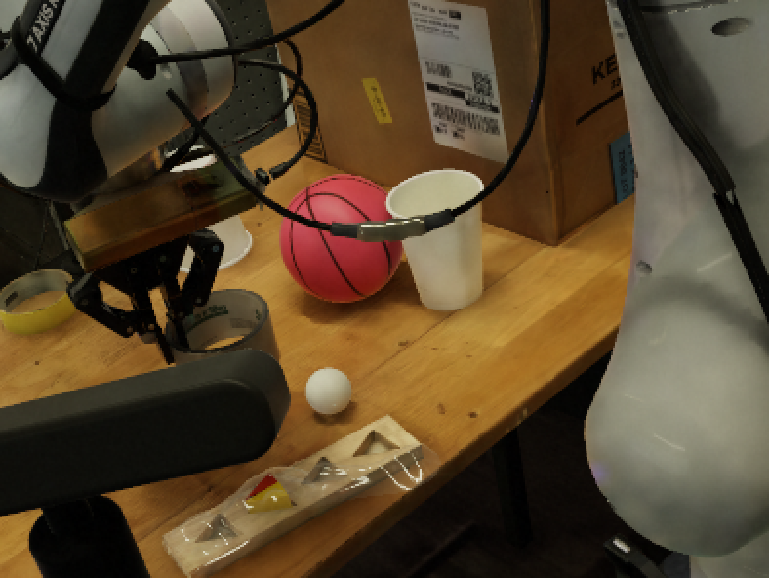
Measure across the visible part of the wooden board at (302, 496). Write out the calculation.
True size ≈ 21.8 cm
Endpoints: (169, 557), (419, 443)
Apparent size = sqrt((419 - 169)^2 + (557 - 443)^2) = 275 px
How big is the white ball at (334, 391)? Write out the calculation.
True size ≈ 3.8 cm
Endpoints: (306, 391), (351, 391)
Apparent size = 351 - 306 = 45 px
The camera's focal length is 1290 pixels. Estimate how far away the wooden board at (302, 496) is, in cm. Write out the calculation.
Distance from the camera = focal length * true size / apparent size = 1290 * 21.8 / 275 = 102.3 cm
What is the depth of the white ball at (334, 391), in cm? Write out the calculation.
Distance from the camera = focal length * true size / apparent size = 1290 * 3.8 / 45 = 108.9 cm
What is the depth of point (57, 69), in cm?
73.1
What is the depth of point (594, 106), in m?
1.20
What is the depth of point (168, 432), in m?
0.42
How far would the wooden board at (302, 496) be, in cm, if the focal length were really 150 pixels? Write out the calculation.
Distance from the camera = focal length * true size / apparent size = 150 * 21.8 / 275 = 11.9 cm
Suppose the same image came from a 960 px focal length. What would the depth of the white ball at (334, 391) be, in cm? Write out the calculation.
Distance from the camera = focal length * true size / apparent size = 960 * 3.8 / 45 = 81.1 cm
